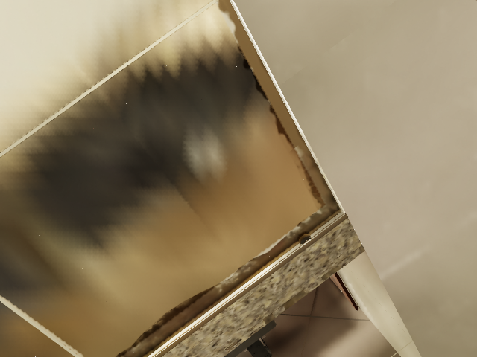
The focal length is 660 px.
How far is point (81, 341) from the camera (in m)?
0.992
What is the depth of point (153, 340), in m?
1.062
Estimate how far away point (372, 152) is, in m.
2.442
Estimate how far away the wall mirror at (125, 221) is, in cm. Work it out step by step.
Real span ≈ 46.9 cm
Edge pixels: (10, 304), (287, 105)
Span in the image = √((287 - 10)² + (304 - 105)²) = 341 px
Depth = focal length · real span / span in the image = 660 · 46.9 / 341 = 90.8 cm
